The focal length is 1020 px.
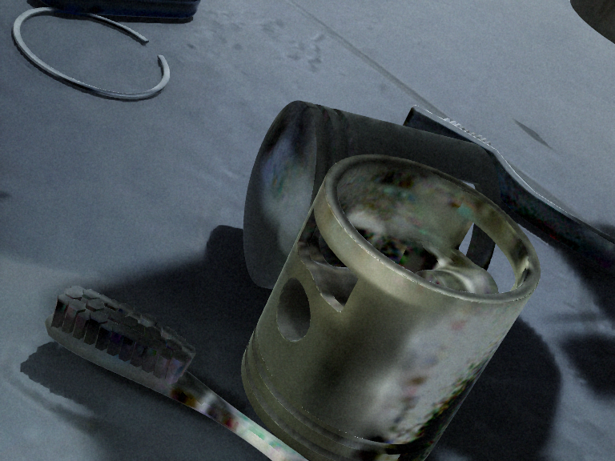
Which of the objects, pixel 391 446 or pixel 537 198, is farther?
pixel 537 198

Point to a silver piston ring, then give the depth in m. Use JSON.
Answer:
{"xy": [118, 26], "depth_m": 0.418}

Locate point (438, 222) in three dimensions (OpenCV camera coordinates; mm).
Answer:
(35, -2, 274)

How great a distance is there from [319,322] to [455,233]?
0.180 feet

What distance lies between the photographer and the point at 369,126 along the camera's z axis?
11.75 inches

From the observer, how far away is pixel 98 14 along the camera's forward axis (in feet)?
1.379

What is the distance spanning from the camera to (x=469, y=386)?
0.251 metres

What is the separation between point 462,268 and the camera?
0.271m

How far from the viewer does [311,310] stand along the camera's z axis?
240 mm

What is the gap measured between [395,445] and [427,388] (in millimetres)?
20

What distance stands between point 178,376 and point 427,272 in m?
0.069

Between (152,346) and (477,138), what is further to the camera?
(477,138)

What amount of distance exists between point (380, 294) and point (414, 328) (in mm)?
11

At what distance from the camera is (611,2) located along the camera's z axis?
0.298 m

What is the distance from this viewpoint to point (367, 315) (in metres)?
0.230

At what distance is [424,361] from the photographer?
0.234 m

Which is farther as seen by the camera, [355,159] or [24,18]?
[24,18]

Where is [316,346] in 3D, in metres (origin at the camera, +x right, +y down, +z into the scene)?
(0.002, 0.027, 0.240)

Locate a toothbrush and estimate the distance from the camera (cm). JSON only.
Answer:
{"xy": [81, 321], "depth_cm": 24.8}
